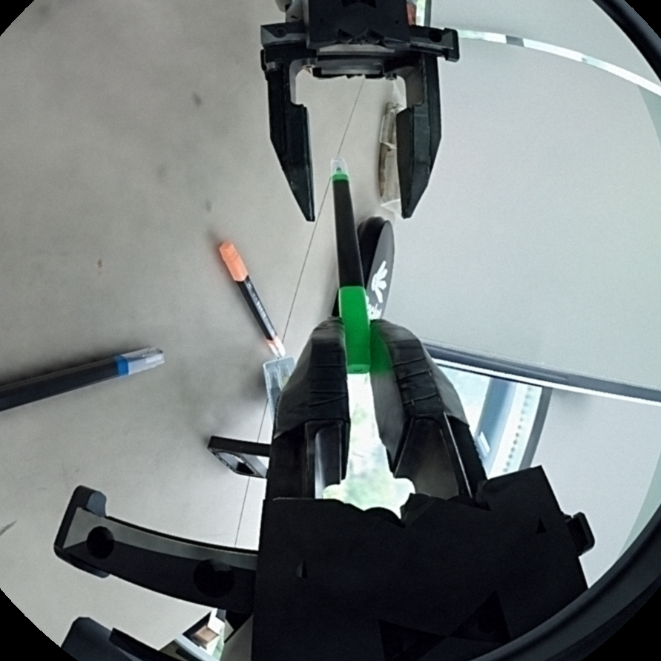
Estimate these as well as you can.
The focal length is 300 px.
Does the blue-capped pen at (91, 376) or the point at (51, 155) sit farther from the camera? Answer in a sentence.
When the blue-capped pen at (91, 376) and the point at (51, 155) are compared by camera distance, the farther is the blue-capped pen at (91, 376).

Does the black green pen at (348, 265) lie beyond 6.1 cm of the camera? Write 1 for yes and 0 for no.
1

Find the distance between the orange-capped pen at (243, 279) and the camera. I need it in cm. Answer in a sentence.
Measured from the camera, the orange-capped pen at (243, 279) is 22.5 cm away.

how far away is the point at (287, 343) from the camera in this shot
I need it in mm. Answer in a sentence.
In this image, the depth of the point at (287, 343) is roughly 348 mm.

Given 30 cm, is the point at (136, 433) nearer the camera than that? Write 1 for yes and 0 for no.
1

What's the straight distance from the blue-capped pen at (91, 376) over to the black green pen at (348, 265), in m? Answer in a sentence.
The distance from the blue-capped pen at (91, 376) to the black green pen at (348, 265) is 0.145 m.

